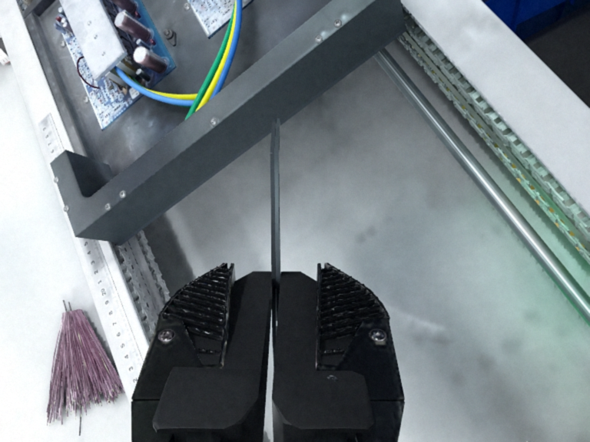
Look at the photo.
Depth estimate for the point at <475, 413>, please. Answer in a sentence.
That's 0.327 m.

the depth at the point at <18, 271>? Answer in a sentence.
Its depth is about 0.411 m.

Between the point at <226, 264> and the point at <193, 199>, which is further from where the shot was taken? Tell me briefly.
Looks like the point at <193, 199>.

